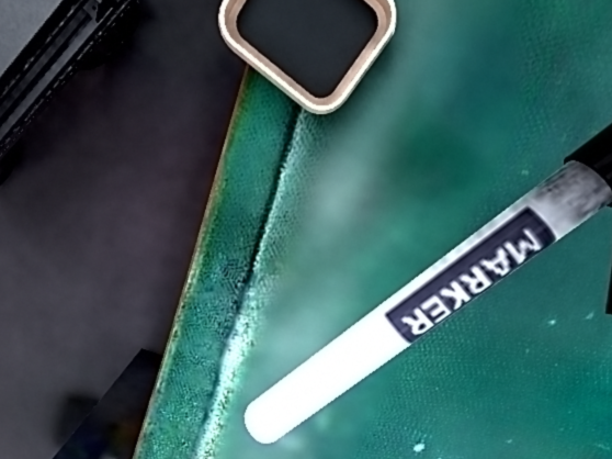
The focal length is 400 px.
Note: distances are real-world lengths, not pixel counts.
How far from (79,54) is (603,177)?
0.681 m

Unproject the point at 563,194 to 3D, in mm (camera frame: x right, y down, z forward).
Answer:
(54, -6, 90)

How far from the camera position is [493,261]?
0.306 ft

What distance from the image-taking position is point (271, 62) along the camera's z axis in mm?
130

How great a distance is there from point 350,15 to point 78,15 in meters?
0.586

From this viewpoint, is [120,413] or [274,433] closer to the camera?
[274,433]

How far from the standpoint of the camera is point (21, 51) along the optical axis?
48.4cm

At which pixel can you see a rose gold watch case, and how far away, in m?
[338,17], 0.128 m

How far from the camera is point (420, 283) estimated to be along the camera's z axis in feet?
0.325

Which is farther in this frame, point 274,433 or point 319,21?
point 319,21

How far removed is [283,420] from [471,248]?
0.066 metres

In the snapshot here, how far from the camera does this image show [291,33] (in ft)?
0.422

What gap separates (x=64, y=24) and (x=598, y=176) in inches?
23.65

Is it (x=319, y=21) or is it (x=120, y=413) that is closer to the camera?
(x=319, y=21)

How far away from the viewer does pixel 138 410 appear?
2.587 feet

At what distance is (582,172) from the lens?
0.296 ft

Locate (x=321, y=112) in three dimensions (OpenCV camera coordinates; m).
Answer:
(0.004, -0.034, 0.130)

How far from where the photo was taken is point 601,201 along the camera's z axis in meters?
0.090
